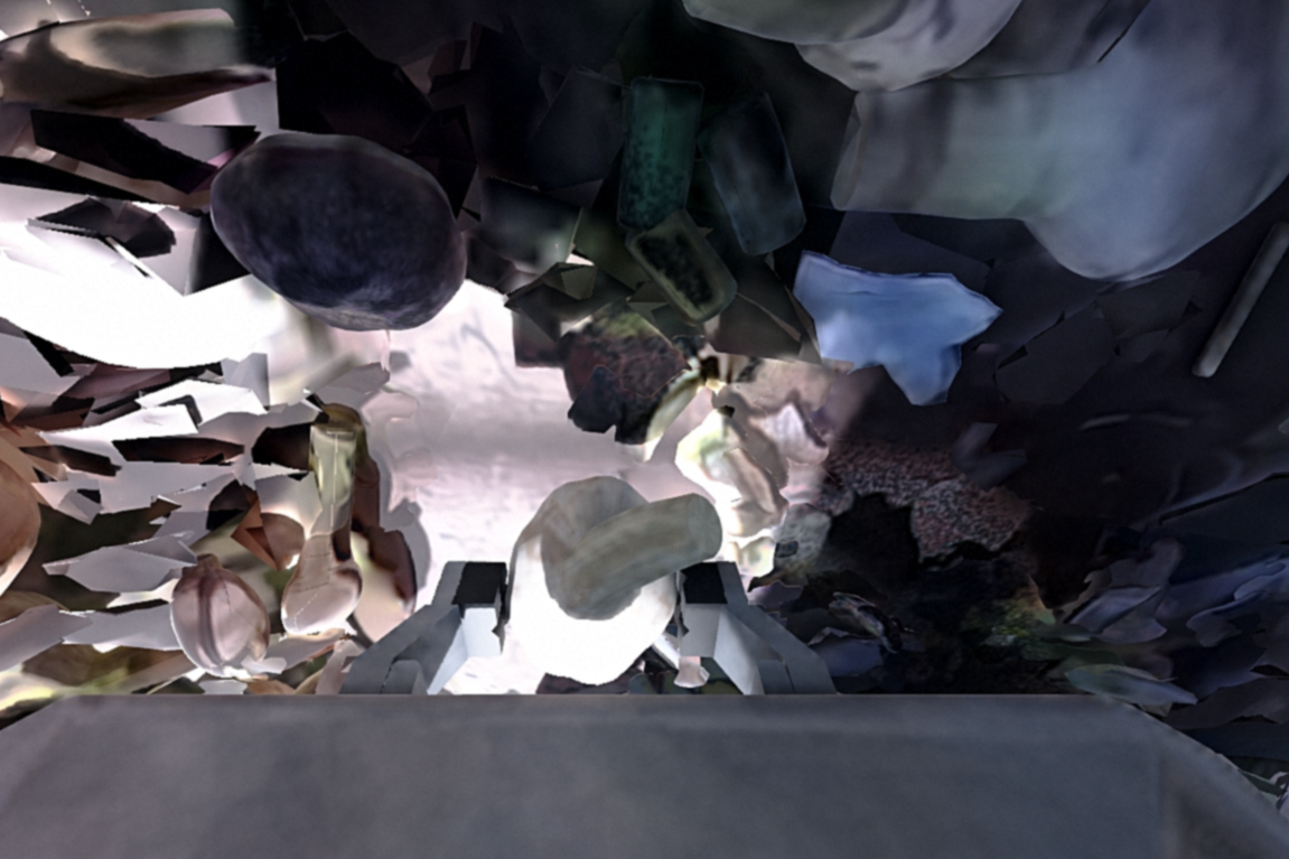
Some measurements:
Q1. Determine the physical width of the white garlic bulb near (564,591). A rough figure will do.
A1. 4 centimeters

Q2. distance camera the white garlic bulb near (564,591)
A rough figure will do.
A2. 12 centimeters

